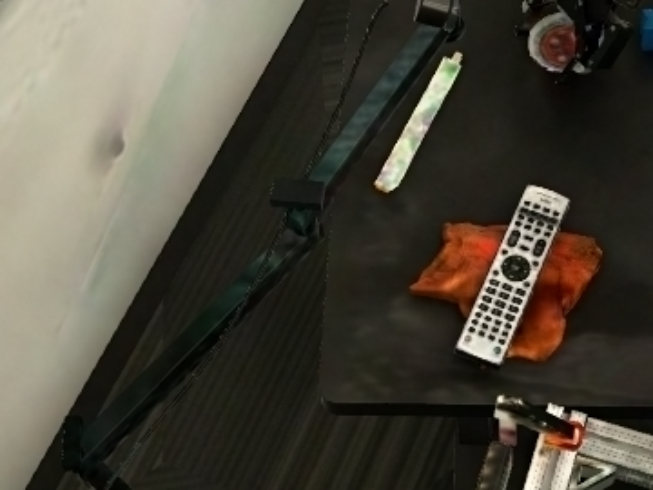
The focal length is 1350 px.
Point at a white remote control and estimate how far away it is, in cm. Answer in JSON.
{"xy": [508, 307], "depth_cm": 132.4}
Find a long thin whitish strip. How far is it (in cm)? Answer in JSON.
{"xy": [432, 98], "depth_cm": 151.9}
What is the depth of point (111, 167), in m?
2.035
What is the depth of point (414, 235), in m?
1.426
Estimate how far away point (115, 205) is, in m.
2.083
